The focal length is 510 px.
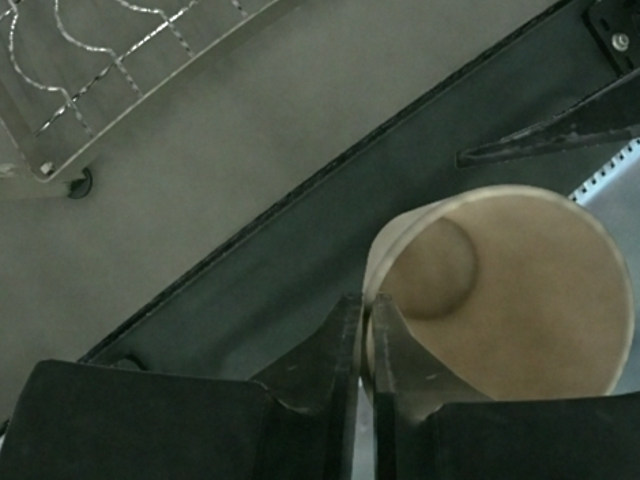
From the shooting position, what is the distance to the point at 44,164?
0.259m

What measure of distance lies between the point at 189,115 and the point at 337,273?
144 mm

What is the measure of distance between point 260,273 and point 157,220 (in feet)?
0.259

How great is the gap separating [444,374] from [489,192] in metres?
0.064

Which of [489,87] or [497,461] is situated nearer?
[497,461]

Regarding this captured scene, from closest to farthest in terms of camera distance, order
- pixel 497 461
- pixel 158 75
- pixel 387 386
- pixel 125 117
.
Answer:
pixel 497 461 < pixel 387 386 < pixel 125 117 < pixel 158 75

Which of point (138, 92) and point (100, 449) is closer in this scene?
point (100, 449)

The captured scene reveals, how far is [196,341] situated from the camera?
0.343m

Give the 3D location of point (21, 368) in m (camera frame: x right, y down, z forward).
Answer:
(-0.234, 0.101, 0.343)

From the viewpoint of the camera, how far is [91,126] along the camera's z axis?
323mm

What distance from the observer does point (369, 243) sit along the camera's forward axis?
1.109 feet

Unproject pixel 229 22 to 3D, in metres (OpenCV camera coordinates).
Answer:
(-0.063, -0.145, 0.317)

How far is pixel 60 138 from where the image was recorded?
1.060 feet

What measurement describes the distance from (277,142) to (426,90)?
0.350 feet

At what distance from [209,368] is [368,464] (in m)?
0.141

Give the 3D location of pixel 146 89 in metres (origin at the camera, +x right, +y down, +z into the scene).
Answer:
(-0.119, -0.100, 0.321)

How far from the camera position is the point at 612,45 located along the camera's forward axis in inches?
12.40

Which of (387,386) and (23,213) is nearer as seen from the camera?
(387,386)

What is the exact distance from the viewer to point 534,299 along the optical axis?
0.648ft

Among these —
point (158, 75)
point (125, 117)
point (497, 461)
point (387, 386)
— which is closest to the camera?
point (497, 461)

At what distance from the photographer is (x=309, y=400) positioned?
0.072 m

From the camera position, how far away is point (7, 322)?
0.338 metres

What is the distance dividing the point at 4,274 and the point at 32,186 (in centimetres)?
12.3
